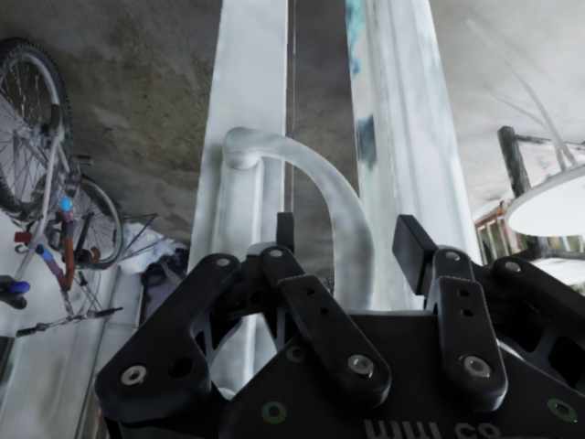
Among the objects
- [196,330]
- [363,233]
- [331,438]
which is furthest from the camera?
[363,233]

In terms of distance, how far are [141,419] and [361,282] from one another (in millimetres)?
111

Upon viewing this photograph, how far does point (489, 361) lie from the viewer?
0.245 feet

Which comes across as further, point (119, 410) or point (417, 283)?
point (417, 283)

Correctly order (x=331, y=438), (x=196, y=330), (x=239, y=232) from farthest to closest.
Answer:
(x=239, y=232), (x=196, y=330), (x=331, y=438)

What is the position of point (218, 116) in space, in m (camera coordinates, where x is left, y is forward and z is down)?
(0.053, 0.242, -0.073)

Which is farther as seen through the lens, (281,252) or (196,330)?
(281,252)

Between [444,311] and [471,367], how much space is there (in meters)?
0.02

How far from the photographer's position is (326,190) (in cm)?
18.3

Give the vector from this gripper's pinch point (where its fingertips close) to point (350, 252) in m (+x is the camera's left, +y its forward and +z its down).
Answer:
(-0.004, -0.005, 0.012)

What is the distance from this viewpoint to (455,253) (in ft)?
0.41

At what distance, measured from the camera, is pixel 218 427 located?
0.07 metres

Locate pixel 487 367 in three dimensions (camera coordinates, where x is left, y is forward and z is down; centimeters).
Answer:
(-4.2, 7.3, 3.2)

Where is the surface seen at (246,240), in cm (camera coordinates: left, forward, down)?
(2.7, 19.6, 1.2)

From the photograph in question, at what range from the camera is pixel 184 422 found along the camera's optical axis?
7.4cm

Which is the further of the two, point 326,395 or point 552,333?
point 552,333

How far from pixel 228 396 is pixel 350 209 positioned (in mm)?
105

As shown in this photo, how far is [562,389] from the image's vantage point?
76mm

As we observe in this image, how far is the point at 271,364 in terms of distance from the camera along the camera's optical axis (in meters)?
0.08

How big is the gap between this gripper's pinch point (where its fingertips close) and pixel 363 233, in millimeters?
11

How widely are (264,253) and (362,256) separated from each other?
64 mm

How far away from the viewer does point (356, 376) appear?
7.1 cm

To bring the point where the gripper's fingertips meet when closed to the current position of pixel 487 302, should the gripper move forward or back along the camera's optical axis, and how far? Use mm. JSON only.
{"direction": "back", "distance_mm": 51}

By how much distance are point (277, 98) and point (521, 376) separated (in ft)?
0.75

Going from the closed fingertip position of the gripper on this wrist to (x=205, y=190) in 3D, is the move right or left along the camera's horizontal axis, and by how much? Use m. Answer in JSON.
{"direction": "left", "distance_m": 0.081}

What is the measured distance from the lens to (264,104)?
0.831 ft

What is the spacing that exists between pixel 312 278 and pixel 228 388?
98 mm
